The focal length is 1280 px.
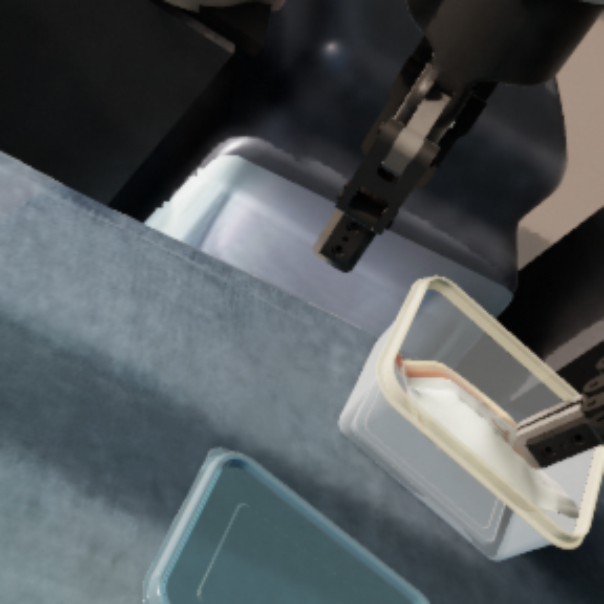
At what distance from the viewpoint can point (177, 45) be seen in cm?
81.9

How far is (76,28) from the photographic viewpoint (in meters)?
0.815

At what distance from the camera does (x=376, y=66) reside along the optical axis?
86.5 cm

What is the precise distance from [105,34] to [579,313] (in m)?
0.435

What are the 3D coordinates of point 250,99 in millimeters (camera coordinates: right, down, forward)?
(-36, -139, 893)

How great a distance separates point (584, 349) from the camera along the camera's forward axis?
39.12 inches

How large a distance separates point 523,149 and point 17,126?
353 mm

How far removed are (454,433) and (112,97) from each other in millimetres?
348

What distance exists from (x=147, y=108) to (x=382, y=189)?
0.344m

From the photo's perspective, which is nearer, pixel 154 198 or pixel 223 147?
pixel 223 147

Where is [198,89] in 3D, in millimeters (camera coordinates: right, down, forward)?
(-68, -139, 842)

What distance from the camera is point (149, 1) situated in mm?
797

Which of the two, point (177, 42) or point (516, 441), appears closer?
point (516, 441)

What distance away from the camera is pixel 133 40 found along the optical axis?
0.819 meters

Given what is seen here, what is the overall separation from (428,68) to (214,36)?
304mm

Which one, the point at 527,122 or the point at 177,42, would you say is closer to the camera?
the point at 177,42

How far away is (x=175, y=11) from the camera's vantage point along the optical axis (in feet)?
2.649

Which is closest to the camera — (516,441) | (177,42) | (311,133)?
(516,441)

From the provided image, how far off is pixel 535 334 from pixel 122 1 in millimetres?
449

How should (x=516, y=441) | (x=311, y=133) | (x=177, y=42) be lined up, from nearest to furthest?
1. (x=516, y=441)
2. (x=177, y=42)
3. (x=311, y=133)

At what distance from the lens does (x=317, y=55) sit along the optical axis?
863 millimetres

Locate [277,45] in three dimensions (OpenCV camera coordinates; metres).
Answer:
(-0.018, -0.181, 0.923)

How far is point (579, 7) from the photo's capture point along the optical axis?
0.519 metres
